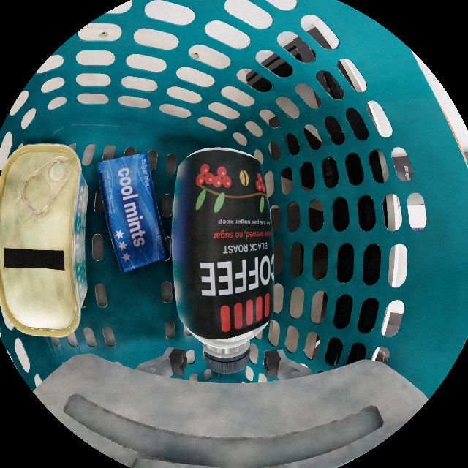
1. What direction, left or right, puts the gripper in line with pixel (269,178)?
A: left
B: right
B: right
2. How far left or right should I steer the arm to line up with pixel (281,224)?
A: right: 2 inches
B: left: 2 inches
A: right: 2 inches
3. the move, not forward, that aims the claw at pixel (297,262)?
A: left: 3 inches and down: 3 inches
B: right: 3 inches and down: 3 inches
C: left: 3 inches and up: 3 inches
D: right: 3 inches and up: 3 inches
D: right: 3 inches and up: 3 inches
4. What is the remaining forward travel for the fingers to reach pixel (297,262)?
A: 2 inches
B: 4 inches
A: 2 inches
5. Determine the axial distance between the fingertips and pixel (269,178).
A: 3 inches
B: 5 inches
A: 3 inches
